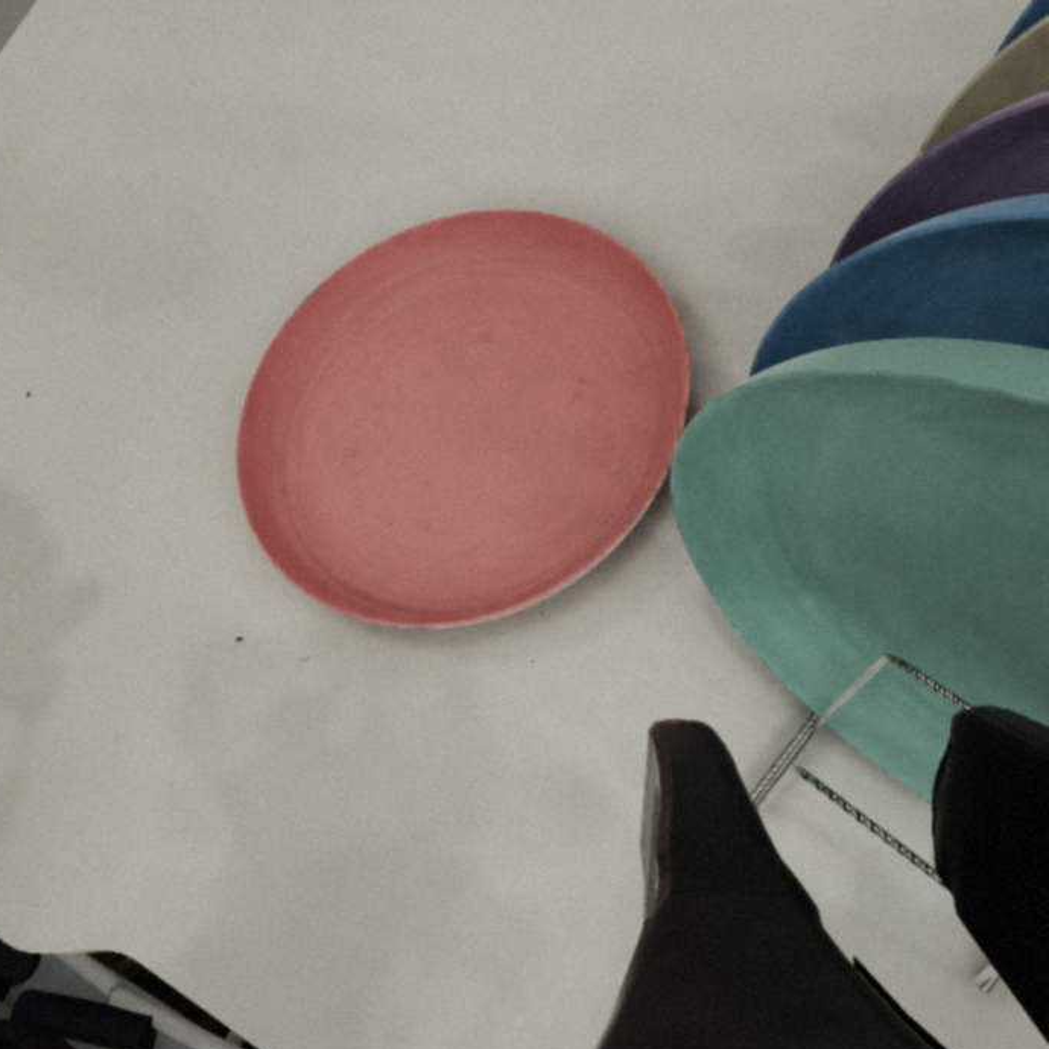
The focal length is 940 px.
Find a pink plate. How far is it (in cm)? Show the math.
Location: (444, 482)
Endpoints: (296, 586), (632, 251)
Apparent size = √((632 − 296)² + (586 − 251)²) = 474 px
Real size ≈ 20.2 cm
Depth = focal length × real size ÷ apparent size = 940 × 20.2 ÷ 474 = 40.1 cm
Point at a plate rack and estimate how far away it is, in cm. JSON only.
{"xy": [770, 783], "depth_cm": 32.6}
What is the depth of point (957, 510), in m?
0.228
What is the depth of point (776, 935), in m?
0.067
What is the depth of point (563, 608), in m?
0.378
